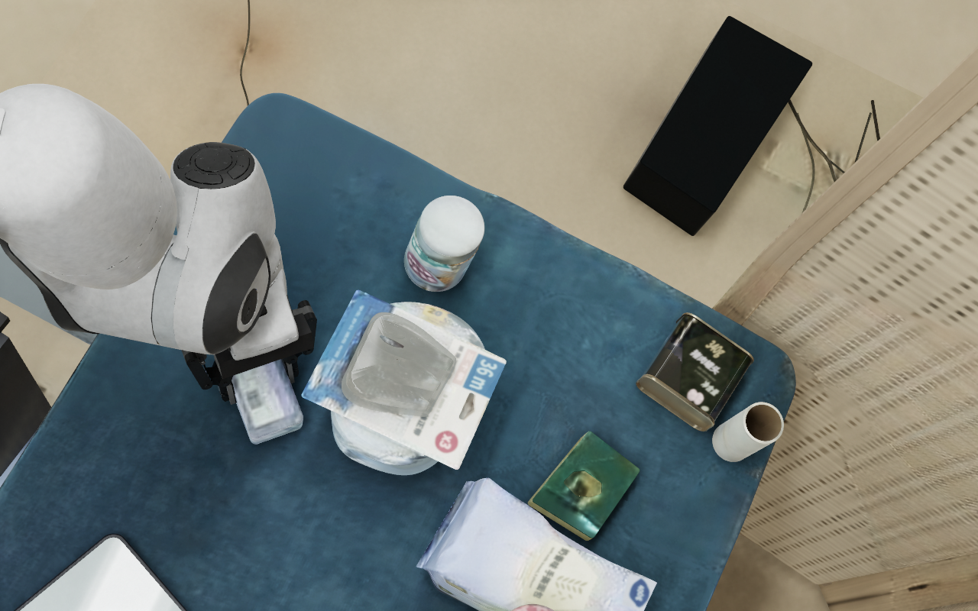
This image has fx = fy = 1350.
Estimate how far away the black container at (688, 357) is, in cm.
151.0
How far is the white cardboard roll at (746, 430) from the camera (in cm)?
138.1
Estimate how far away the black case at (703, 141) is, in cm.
245.8
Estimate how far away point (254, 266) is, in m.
1.151
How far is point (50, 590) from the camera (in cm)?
133.7
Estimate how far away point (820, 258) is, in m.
1.376
